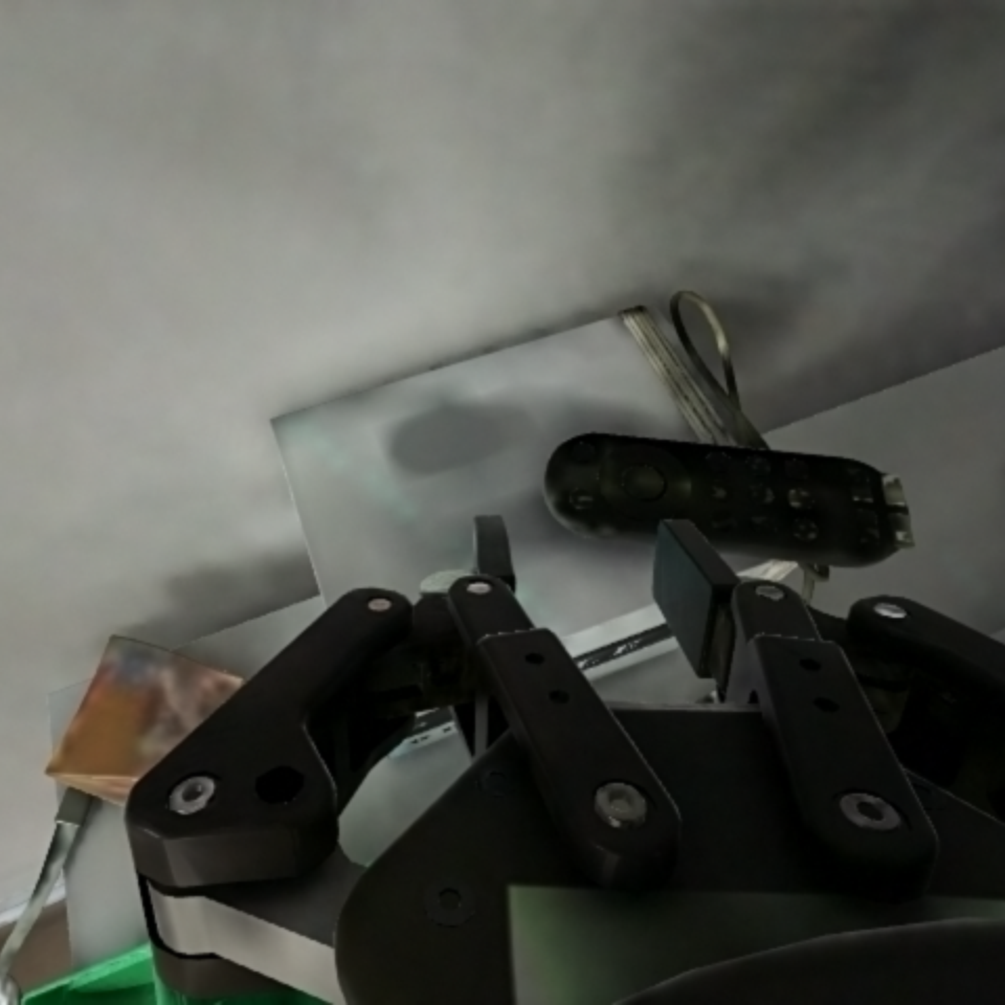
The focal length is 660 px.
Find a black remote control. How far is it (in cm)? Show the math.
Position in the image: (723, 495)
Edges: (544, 479), (910, 519)
Size in pixels = sqrt((910 - 544)**2 + (519 - 479)**2) = 368 px
Actual size ~ 11.5 cm
Distance = focal length * actual size / size in pixels = 660 * 11.5 / 368 = 20.6 cm
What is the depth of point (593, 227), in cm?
23.9
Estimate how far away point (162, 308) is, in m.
0.194
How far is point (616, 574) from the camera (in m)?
0.218
